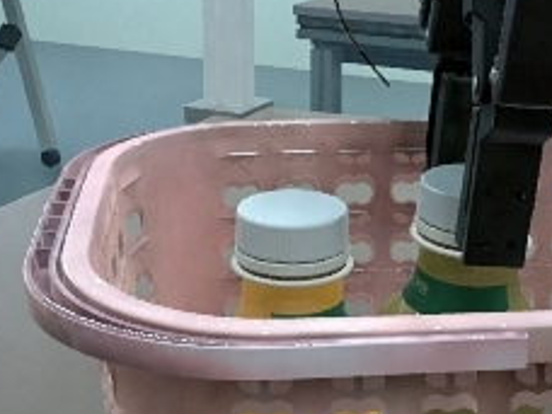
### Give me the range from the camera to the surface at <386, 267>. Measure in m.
0.443

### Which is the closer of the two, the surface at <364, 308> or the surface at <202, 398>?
surface at <202, 398>

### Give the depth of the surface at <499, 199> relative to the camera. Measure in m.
0.342

